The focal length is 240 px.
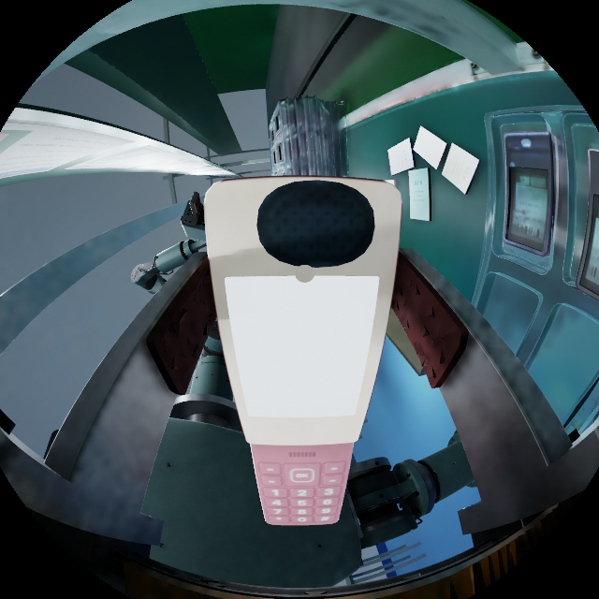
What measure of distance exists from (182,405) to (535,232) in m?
0.516

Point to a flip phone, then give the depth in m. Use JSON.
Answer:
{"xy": [309, 246], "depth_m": 0.060}

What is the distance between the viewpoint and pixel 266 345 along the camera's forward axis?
2.81 inches

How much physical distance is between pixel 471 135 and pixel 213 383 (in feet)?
1.851

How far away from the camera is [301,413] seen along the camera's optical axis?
8.5 centimetres

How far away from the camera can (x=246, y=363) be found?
0.074m

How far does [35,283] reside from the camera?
0.943 ft

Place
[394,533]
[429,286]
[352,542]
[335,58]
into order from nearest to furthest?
1. [429,286]
2. [352,542]
3. [394,533]
4. [335,58]

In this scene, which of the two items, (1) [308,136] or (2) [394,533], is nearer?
(2) [394,533]

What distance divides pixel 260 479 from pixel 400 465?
0.367 meters

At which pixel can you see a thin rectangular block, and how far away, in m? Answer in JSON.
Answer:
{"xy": [417, 186], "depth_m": 0.289}

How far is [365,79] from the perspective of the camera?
13.40 inches

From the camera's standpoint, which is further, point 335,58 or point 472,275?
point 335,58

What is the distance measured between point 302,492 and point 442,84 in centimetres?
42.6

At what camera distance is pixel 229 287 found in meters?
0.064

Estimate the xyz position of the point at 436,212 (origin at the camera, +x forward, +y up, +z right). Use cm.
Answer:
(27.0, 11.8, 18.7)

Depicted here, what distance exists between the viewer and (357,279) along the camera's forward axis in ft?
0.207

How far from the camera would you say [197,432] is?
0.952 ft

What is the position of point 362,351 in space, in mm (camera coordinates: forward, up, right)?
(73, -17, 20)
